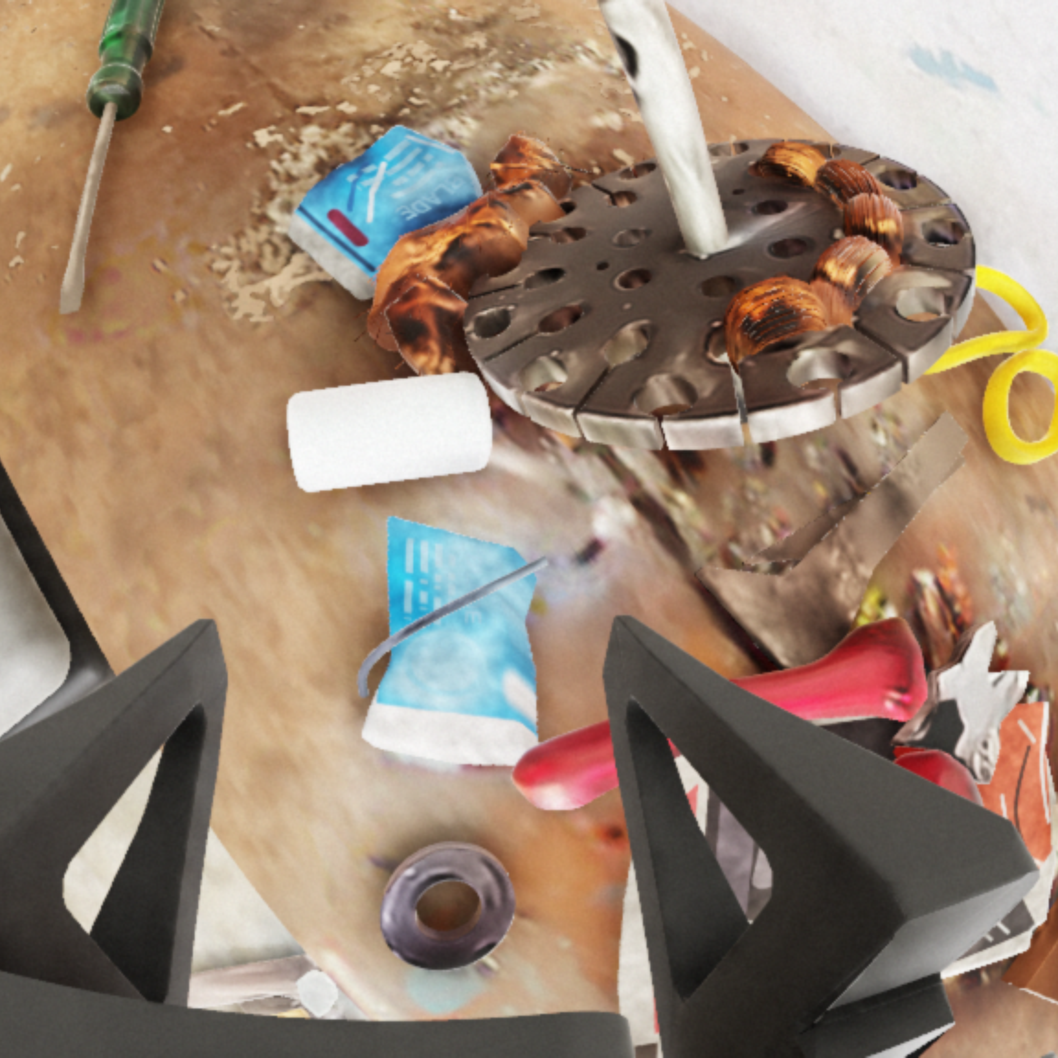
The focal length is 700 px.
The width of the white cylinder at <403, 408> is 1.0 inches.
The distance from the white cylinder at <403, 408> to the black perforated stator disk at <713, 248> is 3.6 inches.
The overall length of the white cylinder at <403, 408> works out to 2.0 inches.
